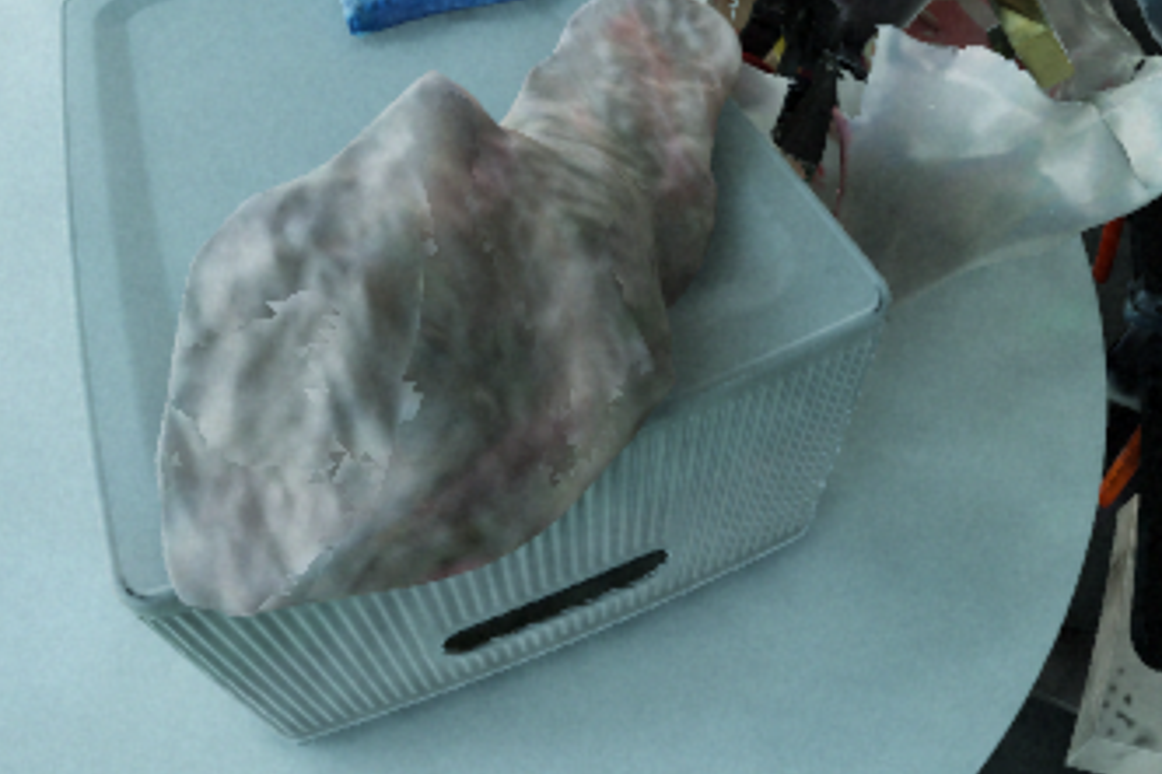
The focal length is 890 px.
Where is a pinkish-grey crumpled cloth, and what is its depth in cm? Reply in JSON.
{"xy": [372, 337], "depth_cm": 20.4}
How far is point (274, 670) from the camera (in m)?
0.291
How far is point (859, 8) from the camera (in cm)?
38.7
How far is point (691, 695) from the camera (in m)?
0.348
